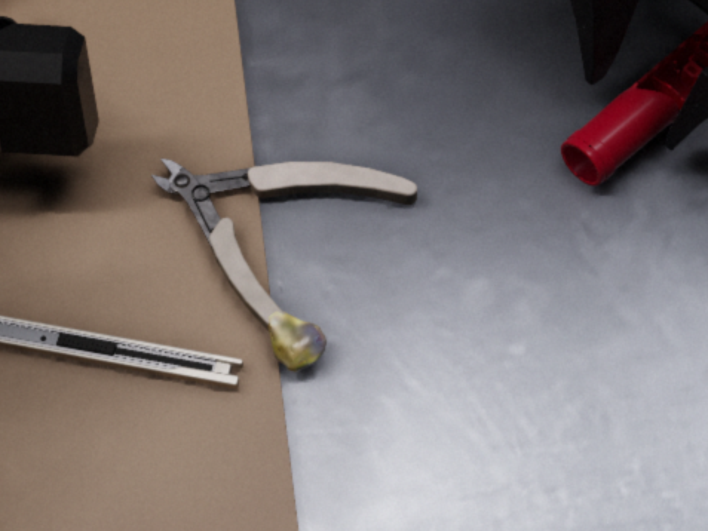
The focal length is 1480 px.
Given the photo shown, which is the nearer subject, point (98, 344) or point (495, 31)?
point (98, 344)

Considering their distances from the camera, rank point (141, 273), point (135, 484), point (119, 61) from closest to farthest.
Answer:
point (135, 484), point (141, 273), point (119, 61)

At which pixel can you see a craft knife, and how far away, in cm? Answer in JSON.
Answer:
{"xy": [187, 365], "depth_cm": 66.4}

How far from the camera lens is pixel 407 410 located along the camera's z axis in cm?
66.2

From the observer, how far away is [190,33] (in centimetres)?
74.9

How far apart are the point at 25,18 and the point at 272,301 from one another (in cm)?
21.1

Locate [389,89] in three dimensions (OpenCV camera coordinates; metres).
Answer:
(0.018, -0.087, 0.735)

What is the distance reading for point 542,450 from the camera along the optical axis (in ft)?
2.141

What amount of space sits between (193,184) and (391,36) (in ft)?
0.431

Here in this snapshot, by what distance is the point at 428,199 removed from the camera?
2.323ft

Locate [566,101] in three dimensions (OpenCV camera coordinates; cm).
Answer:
(10.5, -8.1, 73.0)

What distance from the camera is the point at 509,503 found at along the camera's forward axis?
64.2 cm

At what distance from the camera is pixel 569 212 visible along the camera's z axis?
27.69 inches

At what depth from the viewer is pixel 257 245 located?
69.6 centimetres

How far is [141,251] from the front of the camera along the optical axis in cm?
69.6

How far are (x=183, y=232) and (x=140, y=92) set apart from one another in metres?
0.082

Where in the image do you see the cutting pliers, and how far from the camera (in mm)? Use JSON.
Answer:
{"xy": [297, 338], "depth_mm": 657}

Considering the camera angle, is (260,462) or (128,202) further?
(128,202)

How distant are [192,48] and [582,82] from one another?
0.196m
